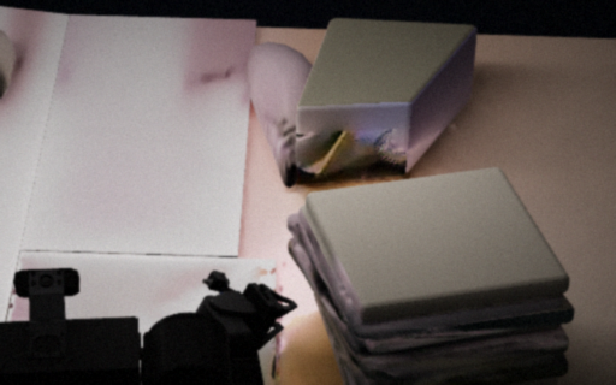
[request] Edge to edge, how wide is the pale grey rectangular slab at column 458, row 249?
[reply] 0.37 meters
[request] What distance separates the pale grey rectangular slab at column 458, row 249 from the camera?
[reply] 3.45 meters
